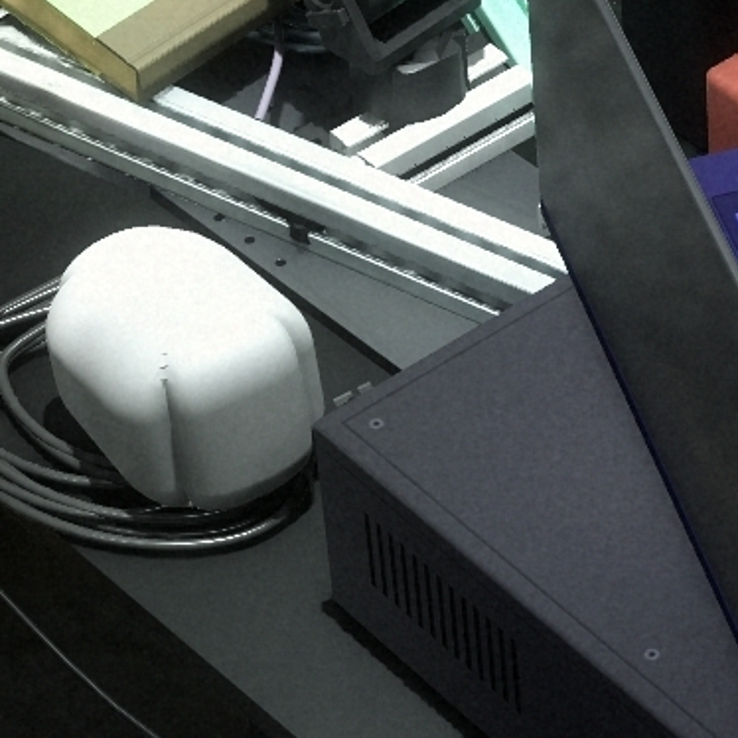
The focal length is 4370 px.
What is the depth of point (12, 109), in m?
2.359
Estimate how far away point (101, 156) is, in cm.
233.9
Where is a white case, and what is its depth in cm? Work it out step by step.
Position in the image: (214, 368)
Edges: (89, 247), (285, 483)
Size in the image = sqrt((285 - 89)^2 + (483 - 247)^2) = 307 px
Actual size ≈ 15.8 cm
Distance = focal length * actual size / size in the image = 4370 * 15.8 / 307 = 224.9 cm
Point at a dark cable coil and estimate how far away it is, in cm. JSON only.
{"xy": [70, 519], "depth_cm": 215.3}
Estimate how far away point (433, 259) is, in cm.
222.8
